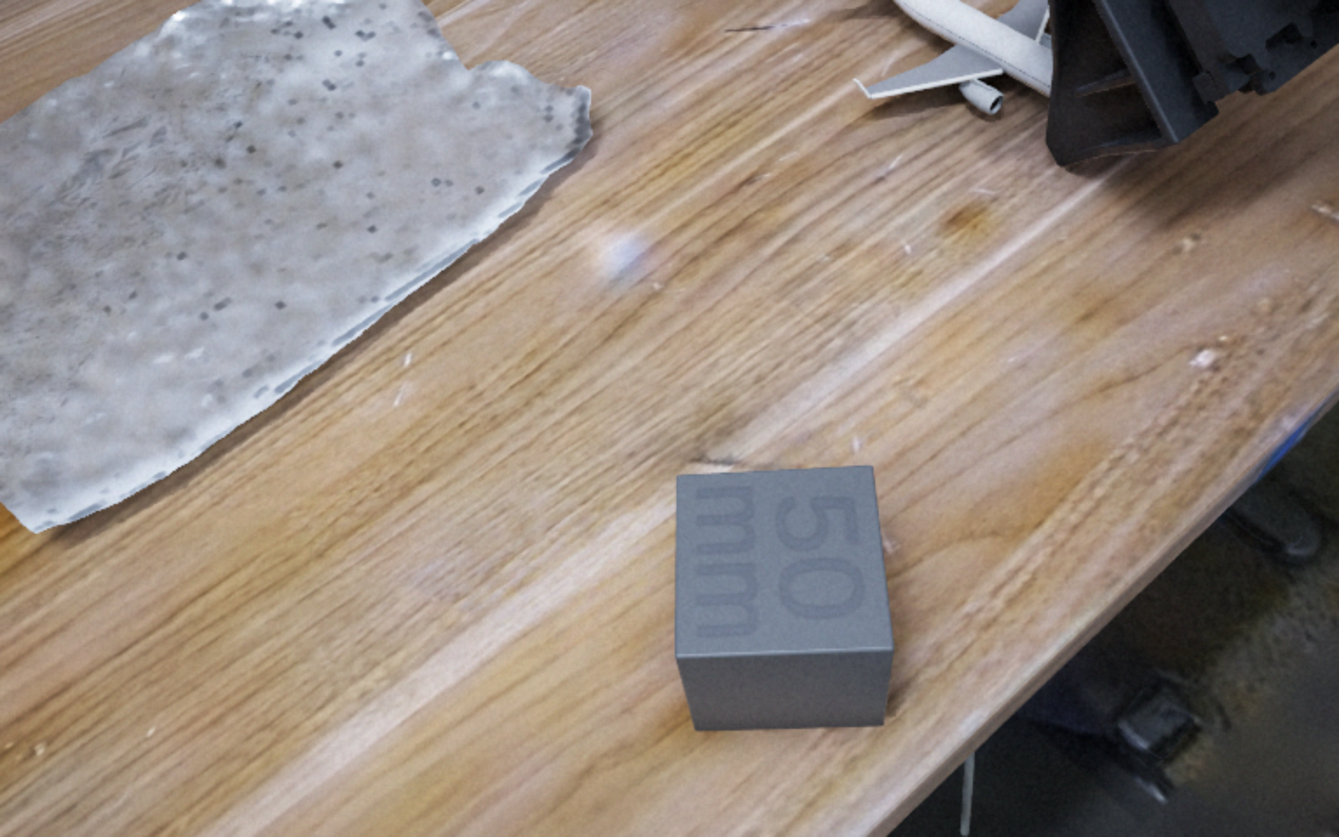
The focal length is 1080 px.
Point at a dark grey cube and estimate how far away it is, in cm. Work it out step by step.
Position in the image: (813, 543)
Edge pixels: (778, 469), (787, 728)
Size in pixels = √((787 - 778)² + (728 - 469)²) = 259 px
Physical size ≈ 7.1 cm
Depth = focal length × physical size / size in pixels = 1080 × 7.1 / 259 = 29.6 cm
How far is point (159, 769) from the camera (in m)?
0.311
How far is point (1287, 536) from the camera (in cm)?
117.7
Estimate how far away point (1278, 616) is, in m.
1.158
